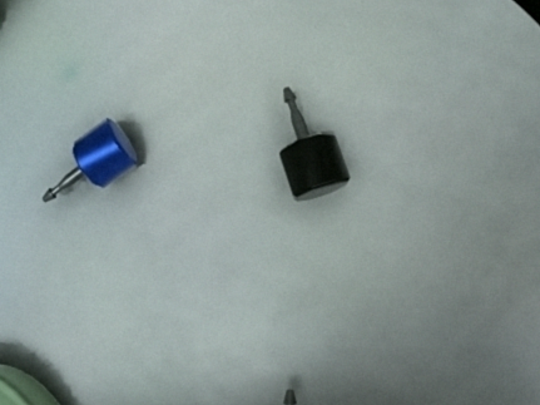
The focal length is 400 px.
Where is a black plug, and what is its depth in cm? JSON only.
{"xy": [321, 153], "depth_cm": 10.8}
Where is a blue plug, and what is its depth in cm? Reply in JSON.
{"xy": [93, 157], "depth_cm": 10.7}
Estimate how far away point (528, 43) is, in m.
0.13
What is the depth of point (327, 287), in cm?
12.3
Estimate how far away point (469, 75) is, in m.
0.13
